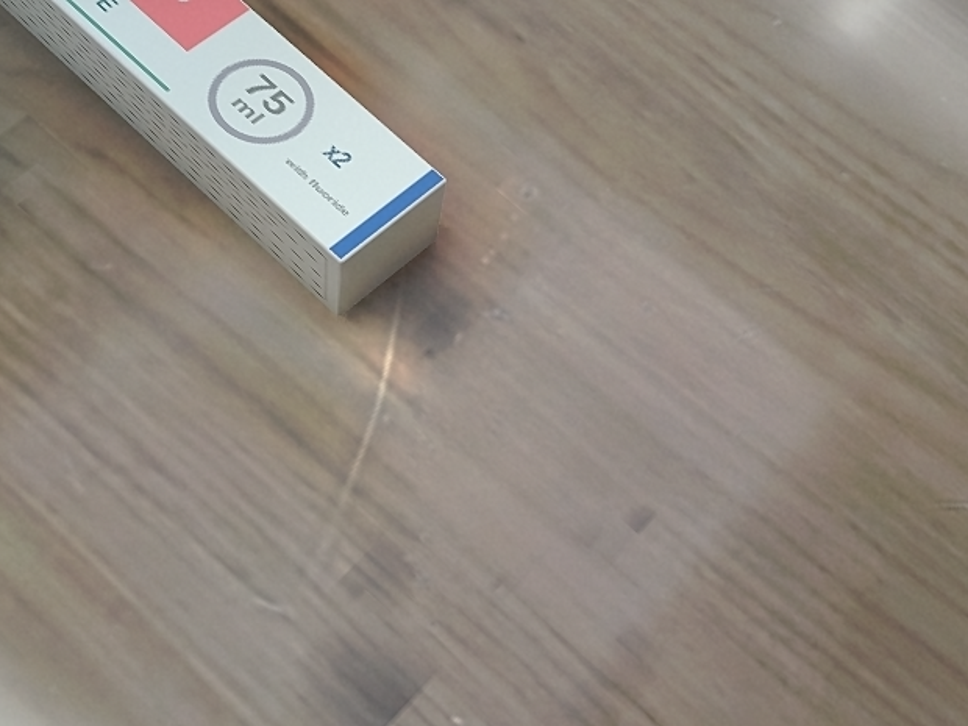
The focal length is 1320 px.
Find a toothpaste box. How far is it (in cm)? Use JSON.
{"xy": [267, 177], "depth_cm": 31.5}
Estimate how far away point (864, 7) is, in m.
0.39
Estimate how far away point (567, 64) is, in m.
0.37
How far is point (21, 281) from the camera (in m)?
0.33
